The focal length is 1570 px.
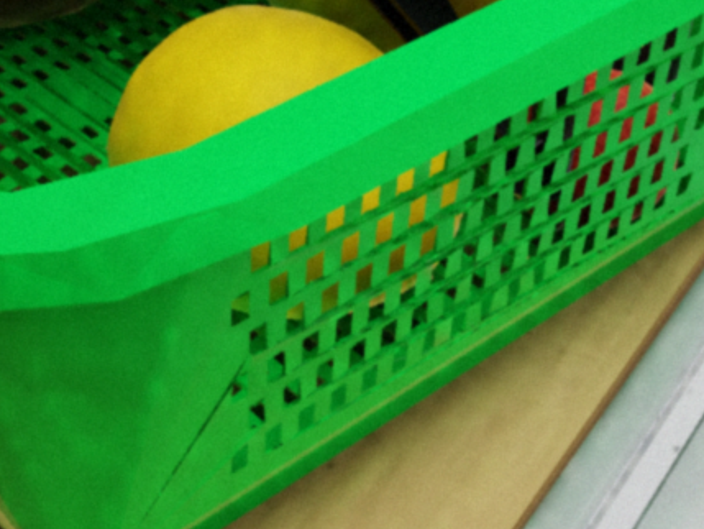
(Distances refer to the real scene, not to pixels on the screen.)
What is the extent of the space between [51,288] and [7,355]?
0.03 meters

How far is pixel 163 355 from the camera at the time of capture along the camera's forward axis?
0.842 ft

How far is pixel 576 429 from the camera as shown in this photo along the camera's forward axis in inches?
12.72

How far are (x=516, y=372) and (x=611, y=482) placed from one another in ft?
0.13

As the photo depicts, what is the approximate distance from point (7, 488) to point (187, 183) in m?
0.08

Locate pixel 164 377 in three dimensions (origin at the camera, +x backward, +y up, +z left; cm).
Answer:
(-26.1, -1.8, 3.0)

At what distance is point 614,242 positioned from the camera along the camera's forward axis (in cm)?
34.6

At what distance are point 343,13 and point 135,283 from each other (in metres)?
0.21

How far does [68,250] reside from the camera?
213mm

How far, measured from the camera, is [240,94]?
0.31 meters

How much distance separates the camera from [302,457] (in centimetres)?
31.6

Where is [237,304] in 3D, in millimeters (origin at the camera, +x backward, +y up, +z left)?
(-330, -8, 23)

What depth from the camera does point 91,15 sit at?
467 mm

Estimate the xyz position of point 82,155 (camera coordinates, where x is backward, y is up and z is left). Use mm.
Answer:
(-407, 28, 67)

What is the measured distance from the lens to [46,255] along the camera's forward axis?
8.41 inches

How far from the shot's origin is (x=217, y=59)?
315mm
